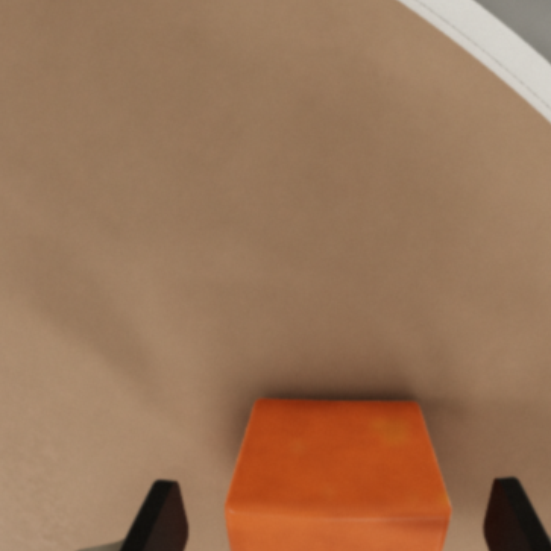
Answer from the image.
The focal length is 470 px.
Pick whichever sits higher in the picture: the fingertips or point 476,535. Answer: the fingertips
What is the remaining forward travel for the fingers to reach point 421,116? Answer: ~1.6 cm
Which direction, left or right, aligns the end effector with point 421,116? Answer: right
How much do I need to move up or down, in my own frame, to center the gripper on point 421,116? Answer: up 10.0 cm
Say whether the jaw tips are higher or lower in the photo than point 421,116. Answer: lower
